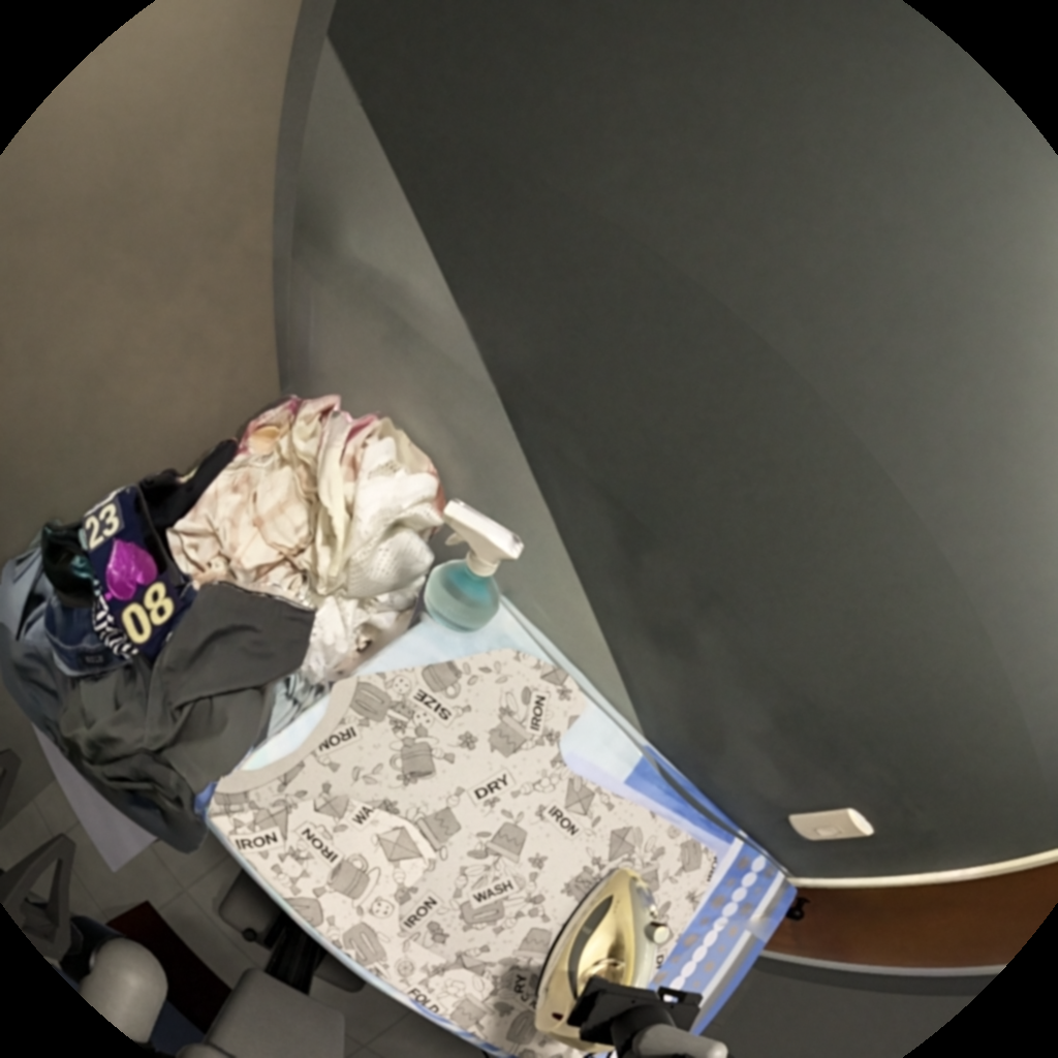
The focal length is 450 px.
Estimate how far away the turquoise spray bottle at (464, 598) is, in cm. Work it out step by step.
Physical span ≈ 9.1 cm
Edge pixels: (428, 577), (494, 615)
Span in the image = √((494 − 428)² + (615 − 577)²) = 76 px
Depth = focal length × physical span ÷ span in the image = 450 × 9.1 ÷ 76 = 53.9 cm
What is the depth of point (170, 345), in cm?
47.6
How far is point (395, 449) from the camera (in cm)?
54.6
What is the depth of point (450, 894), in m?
0.403
